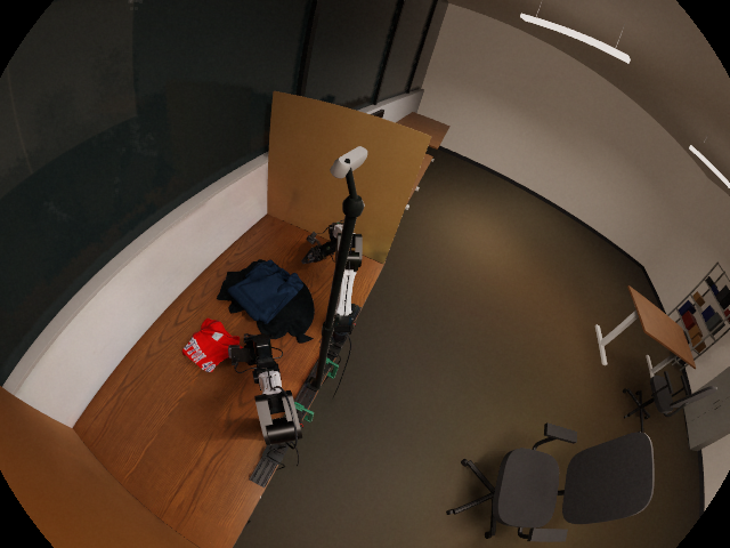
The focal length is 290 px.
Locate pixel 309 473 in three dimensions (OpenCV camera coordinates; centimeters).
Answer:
(-32.8, 118.0, 138.7)

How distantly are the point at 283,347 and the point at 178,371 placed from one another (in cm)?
47.1

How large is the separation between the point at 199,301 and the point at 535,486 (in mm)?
2049

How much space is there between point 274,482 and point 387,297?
169.6cm

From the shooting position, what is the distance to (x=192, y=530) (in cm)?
56.0

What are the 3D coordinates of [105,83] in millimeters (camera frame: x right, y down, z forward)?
(-762, -557, 450)

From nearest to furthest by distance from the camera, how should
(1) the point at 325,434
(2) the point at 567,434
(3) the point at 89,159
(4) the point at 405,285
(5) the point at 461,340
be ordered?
(3) the point at 89,159 < (2) the point at 567,434 < (1) the point at 325,434 < (5) the point at 461,340 < (4) the point at 405,285

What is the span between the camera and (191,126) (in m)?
0.89

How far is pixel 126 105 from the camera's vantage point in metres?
0.57

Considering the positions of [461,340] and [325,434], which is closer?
[325,434]

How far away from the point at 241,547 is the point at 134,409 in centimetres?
103.1

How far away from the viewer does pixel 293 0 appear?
0.92 m

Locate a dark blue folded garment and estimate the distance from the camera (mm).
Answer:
(273,292), 1217 mm

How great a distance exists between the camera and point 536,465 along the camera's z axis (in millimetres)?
1186

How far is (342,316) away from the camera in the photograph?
1.12 metres

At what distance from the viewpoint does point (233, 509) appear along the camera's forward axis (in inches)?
26.20

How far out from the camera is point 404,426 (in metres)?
1.72

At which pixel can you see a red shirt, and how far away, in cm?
(209,341), 102.2 cm

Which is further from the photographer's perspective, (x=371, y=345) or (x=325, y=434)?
(x=371, y=345)
